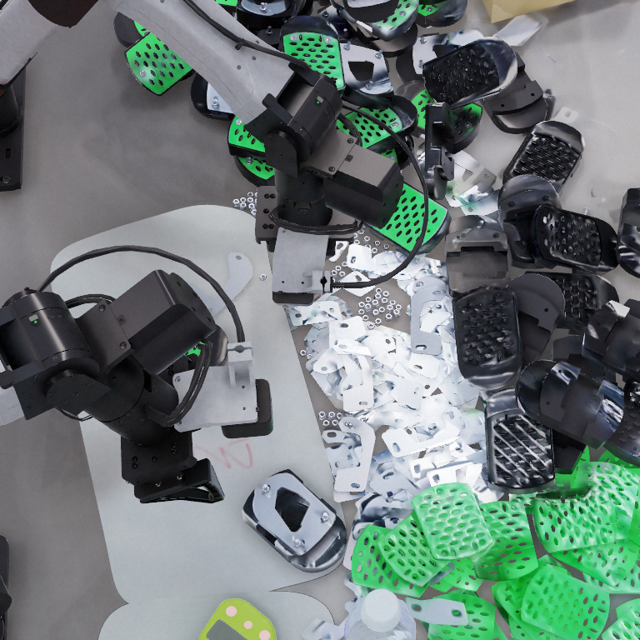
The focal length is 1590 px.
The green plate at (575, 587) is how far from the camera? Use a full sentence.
From where the picture was taken, the green plate at (575, 587) is about 1.52 m away.
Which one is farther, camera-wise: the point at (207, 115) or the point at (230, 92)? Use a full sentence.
Of the point at (207, 115) and the point at (230, 92), the more remote from the camera is the point at (207, 115).
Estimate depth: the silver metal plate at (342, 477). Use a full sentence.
From the viewpoint of this photo, the silver metal plate at (342, 477) is 1.59 m away.
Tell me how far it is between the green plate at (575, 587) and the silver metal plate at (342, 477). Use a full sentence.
The real-world distance between the green plate at (575, 587) and the silver metal plate at (342, 477) is approximately 0.25 m.
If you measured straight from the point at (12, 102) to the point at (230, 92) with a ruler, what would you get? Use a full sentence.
The distance from the point at (12, 102) to the point at (230, 92) is 0.40 m.
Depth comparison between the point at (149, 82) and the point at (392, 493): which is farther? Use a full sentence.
Out of the point at (149, 82) and the point at (392, 493), the one further from the camera is the point at (149, 82).
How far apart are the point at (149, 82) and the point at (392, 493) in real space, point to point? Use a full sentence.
The distance separating the point at (149, 82) and the point at (392, 493) is roughly 0.58 m.
